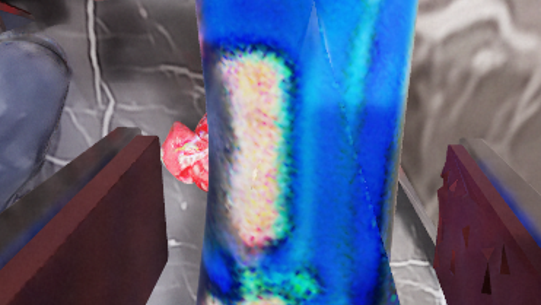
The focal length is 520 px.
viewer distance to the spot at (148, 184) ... 0.075 m
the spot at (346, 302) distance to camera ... 0.075 m
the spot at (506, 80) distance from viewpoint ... 0.120 m
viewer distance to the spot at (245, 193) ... 0.074 m
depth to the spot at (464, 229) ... 0.064 m
